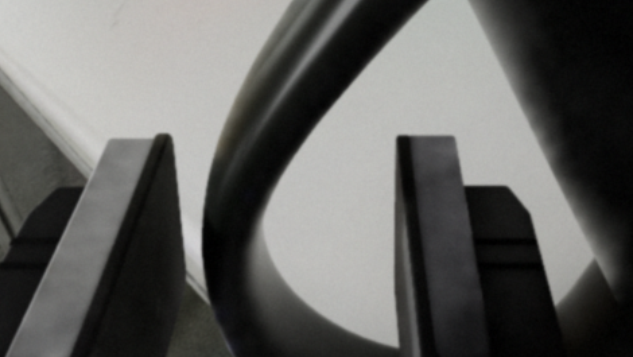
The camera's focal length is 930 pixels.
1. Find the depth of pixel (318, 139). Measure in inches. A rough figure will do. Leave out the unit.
8
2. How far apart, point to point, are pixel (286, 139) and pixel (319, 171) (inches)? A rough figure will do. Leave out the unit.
5
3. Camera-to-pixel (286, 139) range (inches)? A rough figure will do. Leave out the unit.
3
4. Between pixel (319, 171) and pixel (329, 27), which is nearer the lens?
pixel (329, 27)
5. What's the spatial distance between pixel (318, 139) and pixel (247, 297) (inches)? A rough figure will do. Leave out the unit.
5
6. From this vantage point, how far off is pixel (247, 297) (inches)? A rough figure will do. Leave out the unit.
4
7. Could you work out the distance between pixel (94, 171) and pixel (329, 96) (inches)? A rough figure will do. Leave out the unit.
1
